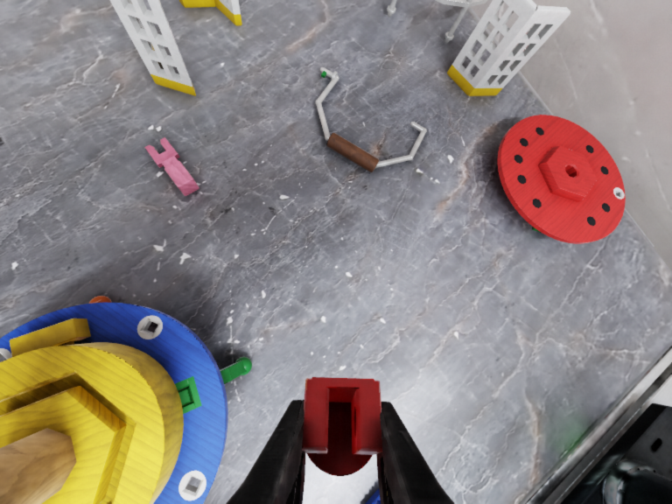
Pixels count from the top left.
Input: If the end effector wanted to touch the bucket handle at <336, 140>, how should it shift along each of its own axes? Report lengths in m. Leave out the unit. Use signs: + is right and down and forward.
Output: [-0.007, -0.083, 0.262]
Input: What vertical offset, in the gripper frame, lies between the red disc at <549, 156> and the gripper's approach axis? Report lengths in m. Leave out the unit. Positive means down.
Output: -0.066
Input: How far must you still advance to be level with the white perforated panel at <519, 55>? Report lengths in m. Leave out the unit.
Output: 0.326
